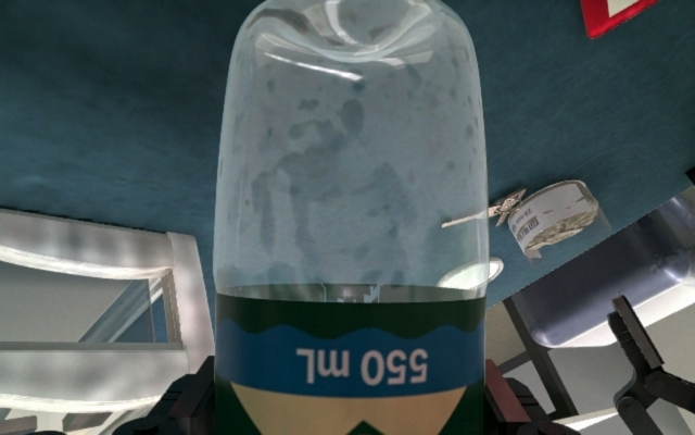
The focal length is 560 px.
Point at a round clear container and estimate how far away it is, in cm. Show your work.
Pixel: (534, 251)
Edge pixels: (520, 247), (595, 201)
Span in the image = √((595 - 520)² + (247 - 201)²) = 88 px
True span ≈ 5.7 cm
Distance from the camera = focal length · true span / span in the image = 560 · 5.7 / 88 = 36.3 cm
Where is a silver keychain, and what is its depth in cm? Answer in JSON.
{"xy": [506, 202], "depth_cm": 36.4}
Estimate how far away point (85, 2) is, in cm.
17.1
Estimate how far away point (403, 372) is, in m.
0.11
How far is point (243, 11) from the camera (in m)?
0.19
